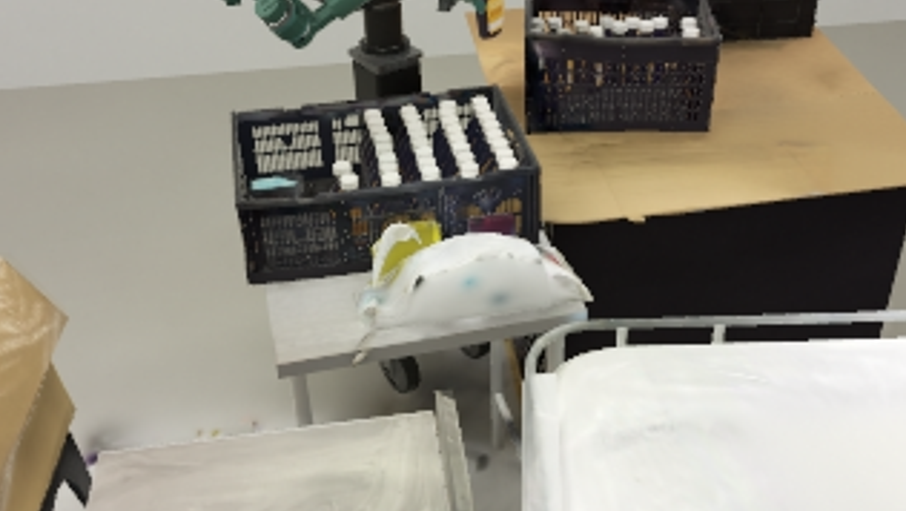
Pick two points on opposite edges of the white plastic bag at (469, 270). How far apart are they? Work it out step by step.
Actual span ≈ 16.4 cm
Edge pixels: (465, 235), (475, 318)
Span in the image = √((475 - 465)² + (318 - 235)²) = 84 px
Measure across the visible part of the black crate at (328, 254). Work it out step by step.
Actual span ≈ 68.4 cm
Edge pixels: (235, 200), (538, 166)
Span in the image = √((538 - 235)² + (200 - 166)²) = 305 px
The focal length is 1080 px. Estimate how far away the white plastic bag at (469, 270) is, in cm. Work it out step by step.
Depth = focal length × actual span / span in the image = 1080 × 16.4 / 84 = 210.9 cm
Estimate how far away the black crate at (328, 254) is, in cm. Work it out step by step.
Depth = focal length × actual span / span in the image = 1080 × 68.4 / 305 = 242.2 cm
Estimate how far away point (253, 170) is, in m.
2.540
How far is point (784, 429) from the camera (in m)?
1.524
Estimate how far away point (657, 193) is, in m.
2.496
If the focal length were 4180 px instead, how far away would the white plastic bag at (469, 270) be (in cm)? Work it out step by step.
Depth = focal length × actual span / span in the image = 4180 × 16.4 / 84 = 816.1 cm
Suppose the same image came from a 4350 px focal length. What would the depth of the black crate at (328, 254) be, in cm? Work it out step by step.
Depth = focal length × actual span / span in the image = 4350 × 68.4 / 305 = 975.5 cm
